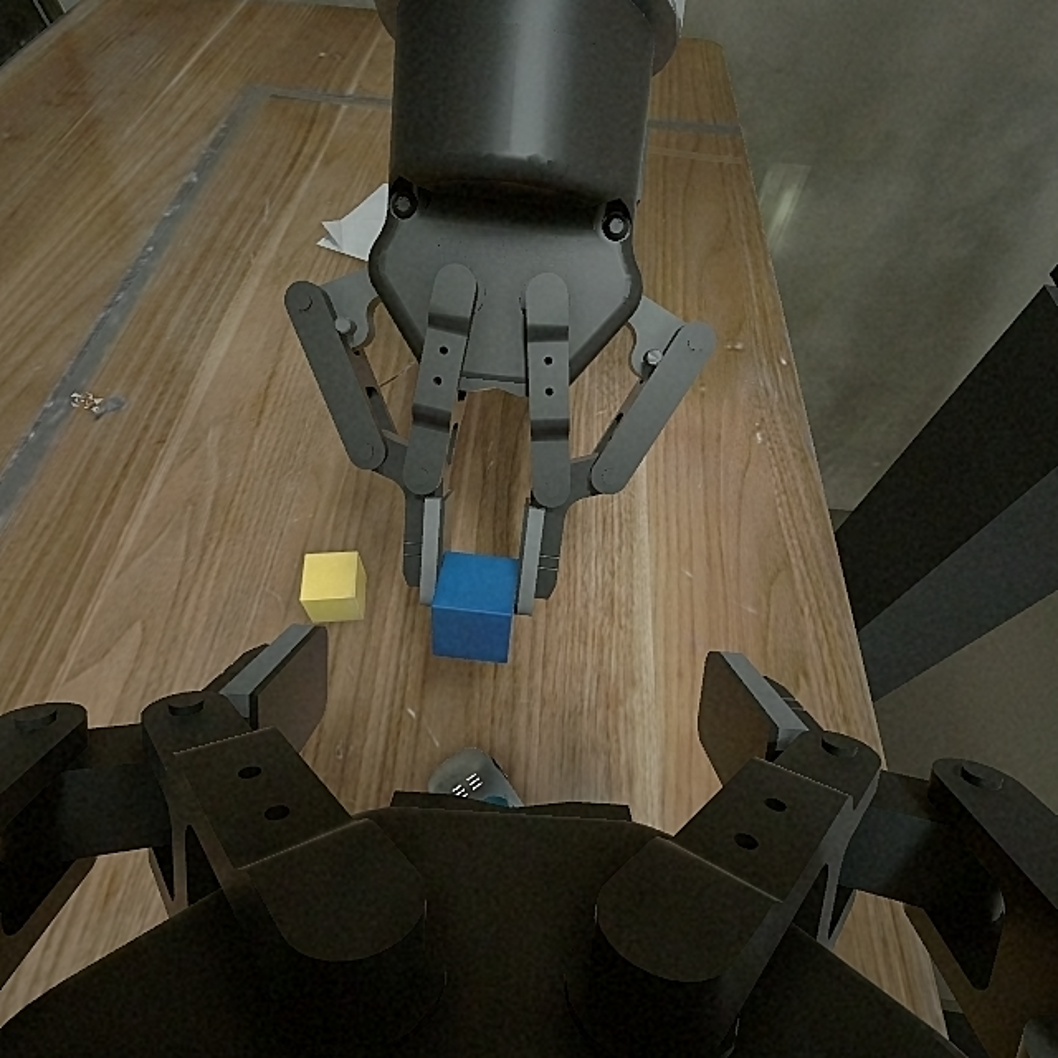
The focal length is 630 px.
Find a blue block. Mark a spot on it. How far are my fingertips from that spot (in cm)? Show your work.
Where the fingertips would meet: pixel (515, 667), depth: about 14.9 cm
Blue block: pixel (483, 597), depth: about 19.8 cm
Ahead = object depth - fingertip depth = 19.8 - 14.9 = 4.9 cm
Right of the fingertips: about -1.1 cm
Down from the fingertips: about -1.1 cm
Distance = sqrt(ahead^2 + right^2 + down^2) = sqrt(4.9^2 + (-1.1)^2 + (-1.1)^2) = 5.1 cm
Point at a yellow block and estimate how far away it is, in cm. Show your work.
Position in the image: (323, 597)
Opposite edges: (331, 552), (334, 621)
Apparent span = sqrt((334 - 331)^2 + (621 - 552)^2) = 69 px
Real span: about 3.5 cm
Distance = focal length * real span / apparent span = 630 * 3.5 / 69 = 32.0 cm
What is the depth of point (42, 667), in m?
0.30
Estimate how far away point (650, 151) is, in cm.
59.3
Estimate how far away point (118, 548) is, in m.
0.34
